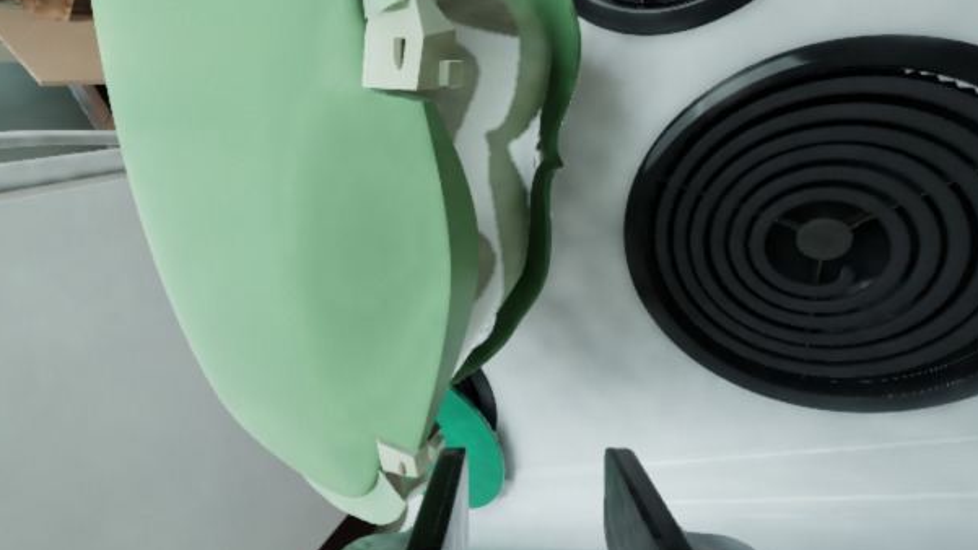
the point at <329, 218> approach-axis distance ahead of gripper = 1 cm
remaining end effector advance to the point at <306, 378> = 4 cm
the point at <306, 378> in-plane end effector correction = left by 8 cm, up by 1 cm
